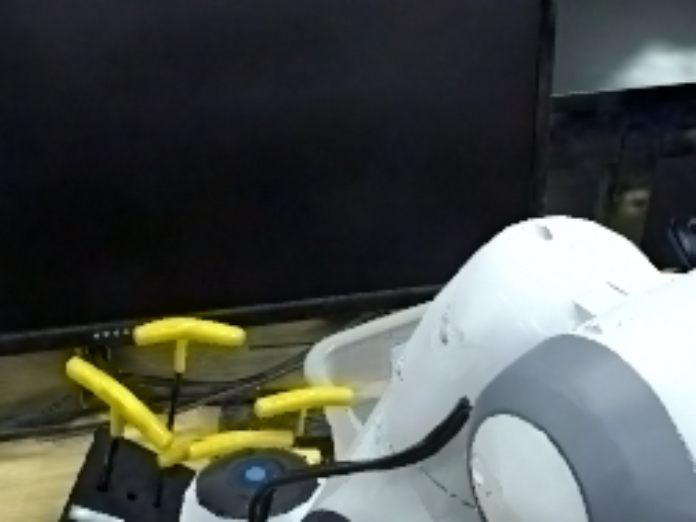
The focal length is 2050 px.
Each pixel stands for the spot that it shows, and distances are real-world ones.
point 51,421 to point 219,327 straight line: 0.9ft
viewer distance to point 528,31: 5.4ft
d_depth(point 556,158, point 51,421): 1.8ft
